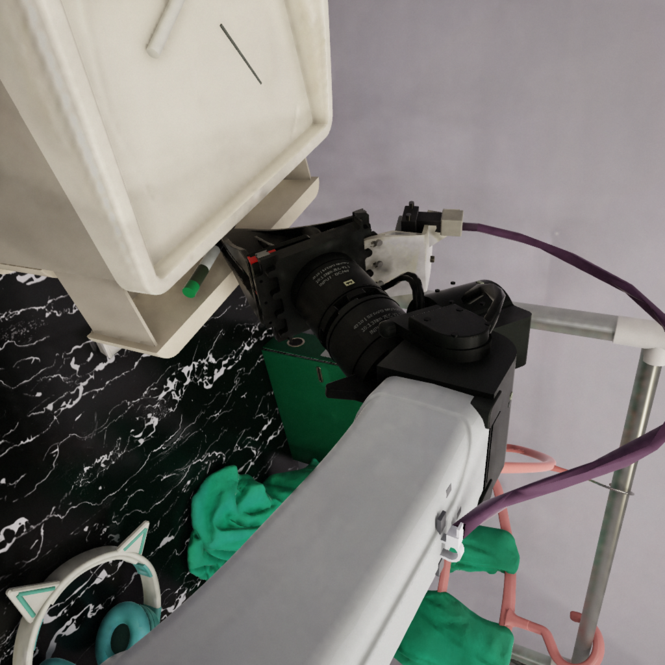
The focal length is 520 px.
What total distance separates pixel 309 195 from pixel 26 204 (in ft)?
0.907

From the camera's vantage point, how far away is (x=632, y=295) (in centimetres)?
33.1

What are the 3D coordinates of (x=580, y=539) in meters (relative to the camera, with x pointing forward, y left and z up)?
(0.852, -0.404, -0.338)

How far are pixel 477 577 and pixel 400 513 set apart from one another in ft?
3.129

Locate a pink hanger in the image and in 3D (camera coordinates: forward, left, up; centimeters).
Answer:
(509,609), at (73.9, -25.0, -39.2)

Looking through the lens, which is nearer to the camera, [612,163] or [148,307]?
[148,307]

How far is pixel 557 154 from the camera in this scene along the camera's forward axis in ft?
2.060

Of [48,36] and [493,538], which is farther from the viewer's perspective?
[493,538]

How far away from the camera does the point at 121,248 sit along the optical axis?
0.307 metres

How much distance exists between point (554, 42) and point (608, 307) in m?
0.324

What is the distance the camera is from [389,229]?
77.7 cm

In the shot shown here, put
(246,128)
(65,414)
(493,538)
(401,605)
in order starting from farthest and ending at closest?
(493,538)
(65,414)
(246,128)
(401,605)

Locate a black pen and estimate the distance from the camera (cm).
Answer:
(203, 267), 41.9 cm

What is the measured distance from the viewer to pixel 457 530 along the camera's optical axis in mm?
186

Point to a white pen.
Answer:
(162, 30)

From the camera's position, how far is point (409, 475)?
0.196m

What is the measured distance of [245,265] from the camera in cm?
39.2

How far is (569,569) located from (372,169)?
738 mm

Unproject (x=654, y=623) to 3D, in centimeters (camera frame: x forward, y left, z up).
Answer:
(85.3, -52.5, -47.5)

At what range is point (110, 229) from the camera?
300 mm
